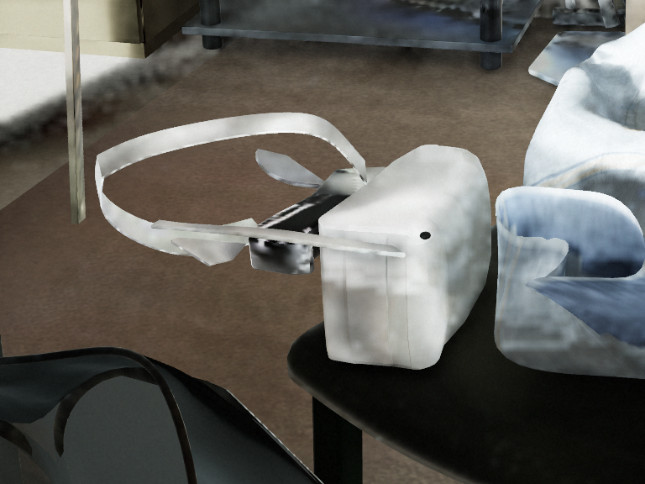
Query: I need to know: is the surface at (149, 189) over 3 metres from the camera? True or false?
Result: false
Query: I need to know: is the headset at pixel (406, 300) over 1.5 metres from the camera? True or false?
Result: false
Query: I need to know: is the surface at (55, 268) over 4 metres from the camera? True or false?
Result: false
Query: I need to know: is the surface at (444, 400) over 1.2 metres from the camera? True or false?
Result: false
